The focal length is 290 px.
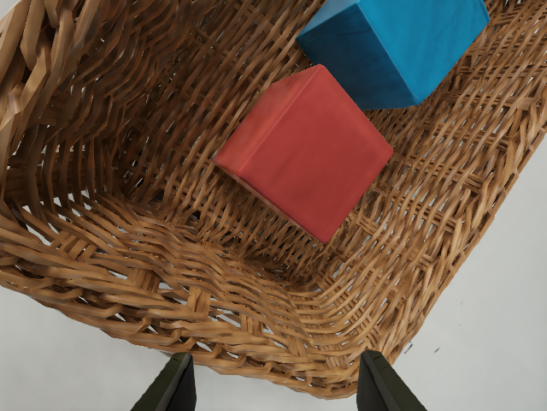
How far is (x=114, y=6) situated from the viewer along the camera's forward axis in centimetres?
7.8

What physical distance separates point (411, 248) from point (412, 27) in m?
0.108

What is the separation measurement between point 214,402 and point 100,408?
7.2cm

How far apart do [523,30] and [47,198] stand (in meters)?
0.259

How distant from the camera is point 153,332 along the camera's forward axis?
0.337 ft

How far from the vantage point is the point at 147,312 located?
9.7 centimetres

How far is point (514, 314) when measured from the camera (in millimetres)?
324

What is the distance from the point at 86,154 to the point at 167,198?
4.0 cm

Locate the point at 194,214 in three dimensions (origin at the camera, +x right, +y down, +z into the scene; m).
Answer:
(-0.045, 0.005, 0.163)

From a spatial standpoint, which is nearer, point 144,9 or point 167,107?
point 144,9

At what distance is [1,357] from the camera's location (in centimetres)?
14.6

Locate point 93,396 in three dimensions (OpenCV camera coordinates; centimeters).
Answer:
(-10.6, 11.3, 17.0)

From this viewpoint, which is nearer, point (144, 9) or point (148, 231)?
point (144, 9)

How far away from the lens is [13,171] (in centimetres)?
8.4

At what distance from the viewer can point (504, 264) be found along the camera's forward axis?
29.0 cm

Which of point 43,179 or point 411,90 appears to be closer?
point 43,179

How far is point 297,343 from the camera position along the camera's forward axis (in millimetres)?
141

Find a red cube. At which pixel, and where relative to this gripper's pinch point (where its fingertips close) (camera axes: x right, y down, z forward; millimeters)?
(313, 121), offset (13, -83, 15)
